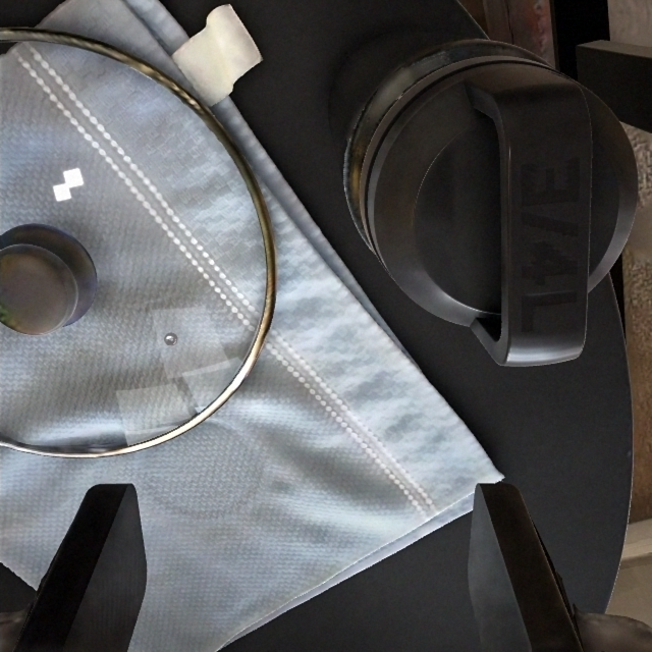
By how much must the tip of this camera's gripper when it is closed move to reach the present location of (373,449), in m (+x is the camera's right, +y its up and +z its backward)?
(0.037, -0.054, -0.388)

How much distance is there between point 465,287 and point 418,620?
0.46 m

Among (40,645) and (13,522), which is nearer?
(40,645)

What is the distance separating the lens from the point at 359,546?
1.797 ft

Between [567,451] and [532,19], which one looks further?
[532,19]

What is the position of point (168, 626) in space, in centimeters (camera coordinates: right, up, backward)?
(-12.3, -23.5, -57.5)

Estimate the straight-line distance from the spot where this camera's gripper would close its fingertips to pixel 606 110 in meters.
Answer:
0.14

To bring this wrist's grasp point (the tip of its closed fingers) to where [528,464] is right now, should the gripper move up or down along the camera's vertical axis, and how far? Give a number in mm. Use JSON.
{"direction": "down", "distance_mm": 67}

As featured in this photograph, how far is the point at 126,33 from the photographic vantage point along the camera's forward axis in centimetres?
40.1

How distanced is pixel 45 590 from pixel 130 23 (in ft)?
1.22

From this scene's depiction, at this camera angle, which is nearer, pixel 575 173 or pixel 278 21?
pixel 575 173

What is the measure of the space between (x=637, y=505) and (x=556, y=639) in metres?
1.55

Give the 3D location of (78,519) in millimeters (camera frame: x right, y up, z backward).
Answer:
(-37, -29, -109)

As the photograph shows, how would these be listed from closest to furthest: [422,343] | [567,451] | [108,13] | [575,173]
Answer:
1. [575,173]
2. [108,13]
3. [422,343]
4. [567,451]

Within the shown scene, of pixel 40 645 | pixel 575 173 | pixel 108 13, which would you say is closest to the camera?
pixel 40 645

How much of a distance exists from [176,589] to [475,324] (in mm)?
432

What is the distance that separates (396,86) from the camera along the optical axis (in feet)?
0.78

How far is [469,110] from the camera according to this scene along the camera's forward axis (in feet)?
0.62

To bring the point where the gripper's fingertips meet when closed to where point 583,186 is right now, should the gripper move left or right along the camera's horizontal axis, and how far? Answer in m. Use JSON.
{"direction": "right", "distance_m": 0.061}

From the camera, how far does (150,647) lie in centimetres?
57.7

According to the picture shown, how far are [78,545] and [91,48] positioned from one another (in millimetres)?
357

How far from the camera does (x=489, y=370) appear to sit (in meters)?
0.50

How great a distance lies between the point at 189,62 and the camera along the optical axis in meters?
0.41

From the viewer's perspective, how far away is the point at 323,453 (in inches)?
20.27

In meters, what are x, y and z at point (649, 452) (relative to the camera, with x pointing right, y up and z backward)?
(0.627, -0.246, -1.425)

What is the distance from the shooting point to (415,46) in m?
0.27

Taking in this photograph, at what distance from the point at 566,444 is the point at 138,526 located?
455 mm
